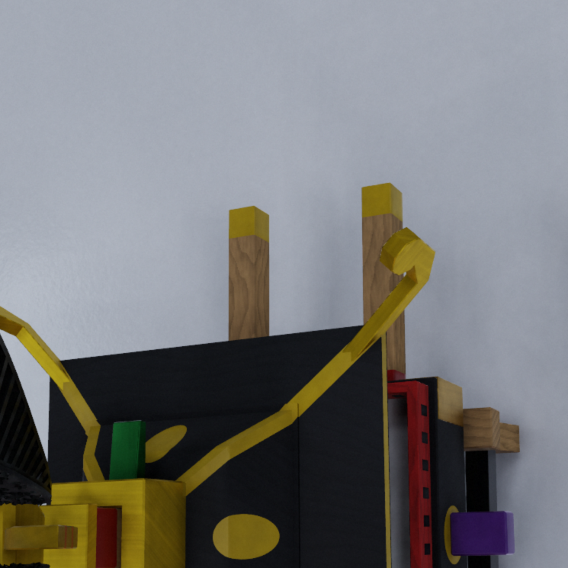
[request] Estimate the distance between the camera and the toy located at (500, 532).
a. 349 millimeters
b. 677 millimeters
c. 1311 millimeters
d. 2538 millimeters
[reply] a. 349 millimeters
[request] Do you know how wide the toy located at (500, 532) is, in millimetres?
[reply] 16 millimeters.
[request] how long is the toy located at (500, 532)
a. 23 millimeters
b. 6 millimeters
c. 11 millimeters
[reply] a. 23 millimeters
